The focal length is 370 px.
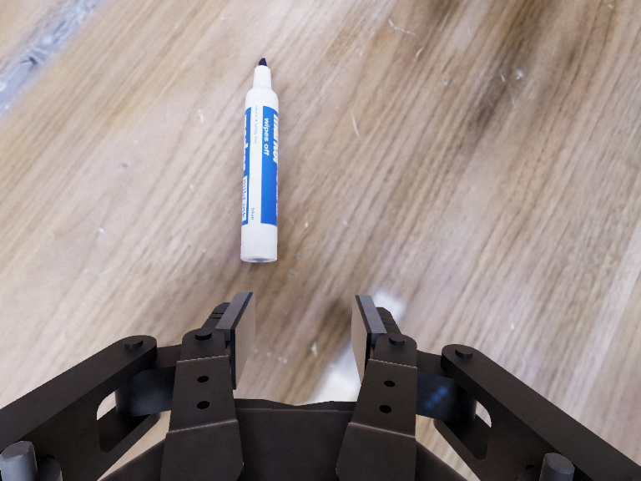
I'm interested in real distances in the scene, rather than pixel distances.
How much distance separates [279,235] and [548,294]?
0.148m

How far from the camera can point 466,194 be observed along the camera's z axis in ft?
0.686

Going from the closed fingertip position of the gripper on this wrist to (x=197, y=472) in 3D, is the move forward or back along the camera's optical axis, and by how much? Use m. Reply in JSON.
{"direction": "back", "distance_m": 0.097}

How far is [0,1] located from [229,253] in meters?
0.211

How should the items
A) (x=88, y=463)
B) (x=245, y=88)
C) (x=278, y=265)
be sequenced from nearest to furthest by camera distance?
(x=88, y=463) < (x=278, y=265) < (x=245, y=88)

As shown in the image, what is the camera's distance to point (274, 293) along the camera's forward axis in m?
0.194

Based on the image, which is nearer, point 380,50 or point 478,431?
point 478,431

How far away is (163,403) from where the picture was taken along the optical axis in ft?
0.347

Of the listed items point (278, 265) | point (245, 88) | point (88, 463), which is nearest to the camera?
point (88, 463)

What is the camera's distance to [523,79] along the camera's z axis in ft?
0.740

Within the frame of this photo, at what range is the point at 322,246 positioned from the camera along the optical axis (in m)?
0.200

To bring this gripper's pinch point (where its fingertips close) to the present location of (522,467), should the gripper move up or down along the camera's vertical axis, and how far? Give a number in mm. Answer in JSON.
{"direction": "down", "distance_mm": 17}

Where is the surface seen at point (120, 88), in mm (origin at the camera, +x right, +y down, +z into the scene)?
(-116, -88, 214)

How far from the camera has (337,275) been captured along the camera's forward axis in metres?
0.197

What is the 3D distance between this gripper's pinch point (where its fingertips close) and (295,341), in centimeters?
4.1

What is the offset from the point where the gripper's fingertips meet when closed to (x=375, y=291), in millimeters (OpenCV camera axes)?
(36, -6, 43)

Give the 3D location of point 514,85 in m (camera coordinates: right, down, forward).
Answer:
(0.118, -0.094, 0.225)

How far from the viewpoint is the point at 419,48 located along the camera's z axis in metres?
0.227

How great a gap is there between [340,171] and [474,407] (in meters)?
0.139

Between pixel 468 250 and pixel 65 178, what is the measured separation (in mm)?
224

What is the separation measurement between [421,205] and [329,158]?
58 millimetres

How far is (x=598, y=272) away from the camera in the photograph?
20.3 cm

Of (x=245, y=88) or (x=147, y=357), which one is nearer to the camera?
(x=147, y=357)

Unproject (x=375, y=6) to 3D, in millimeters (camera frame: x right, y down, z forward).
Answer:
(34, -147, 233)

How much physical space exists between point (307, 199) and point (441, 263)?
80 mm

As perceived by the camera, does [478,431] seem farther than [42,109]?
No

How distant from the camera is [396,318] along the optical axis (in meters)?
0.193
